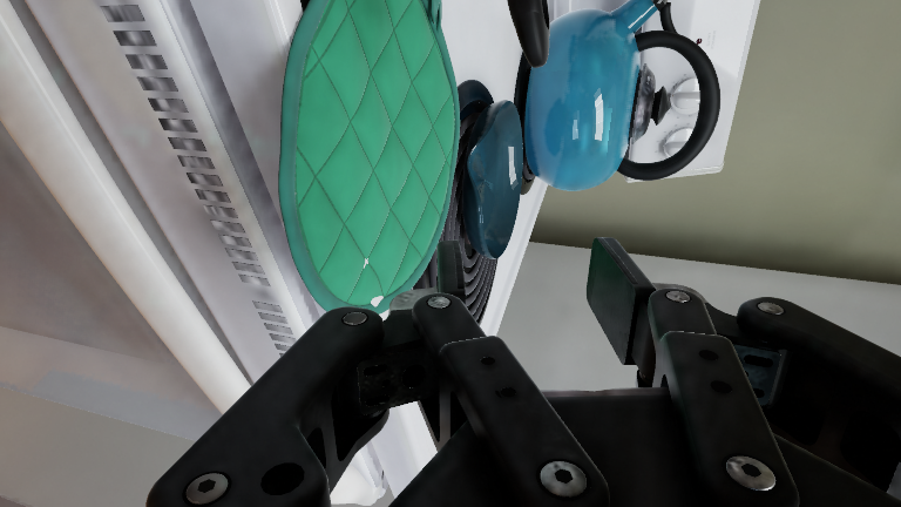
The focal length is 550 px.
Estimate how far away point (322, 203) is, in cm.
24.6
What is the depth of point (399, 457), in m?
0.429
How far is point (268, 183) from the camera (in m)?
0.270
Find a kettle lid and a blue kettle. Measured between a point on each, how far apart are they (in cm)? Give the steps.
Kettle lid: at (647, 80), depth ≈ 58.7 cm
Blue kettle: at (598, 48), depth ≈ 54.7 cm
Gap in the image plane ≈ 6.4 cm
Depth gap = 58.7 − 54.7 = 4.0 cm
Total distance = √(gap in the image plane² + depth gap²) = √(6.4² + 4.0²) = 7.5 cm
